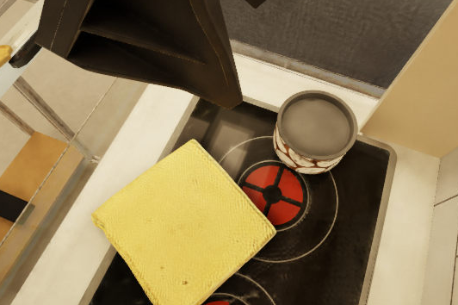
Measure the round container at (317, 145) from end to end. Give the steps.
True span ~ 7.0 cm
Endpoints: (305, 173), (325, 92)
Apparent span = sqrt((325 - 305)**2 + (173 - 92)**2) = 83 px
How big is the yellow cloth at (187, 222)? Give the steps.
True span ~ 9.9 cm
Endpoints: (132, 272), (234, 182)
Apparent span = sqrt((234 - 132)**2 + (272 - 182)**2) = 136 px
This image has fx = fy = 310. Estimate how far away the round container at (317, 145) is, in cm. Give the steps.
Depth = focal length * true span / apparent span = 310 * 7.0 / 83 = 26.1 cm
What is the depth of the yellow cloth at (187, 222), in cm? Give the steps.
Depth = focal length * true span / apparent span = 310 * 9.9 / 136 = 22.6 cm
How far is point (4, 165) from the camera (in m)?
1.000
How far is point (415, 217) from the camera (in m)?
0.257
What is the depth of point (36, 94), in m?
0.657
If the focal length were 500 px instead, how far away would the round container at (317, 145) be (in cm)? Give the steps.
Depth = focal length * true span / apparent span = 500 * 7.0 / 83 = 42.2 cm
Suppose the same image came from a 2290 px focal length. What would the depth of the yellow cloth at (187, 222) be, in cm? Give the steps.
Depth = focal length * true span / apparent span = 2290 * 9.9 / 136 = 166.7 cm
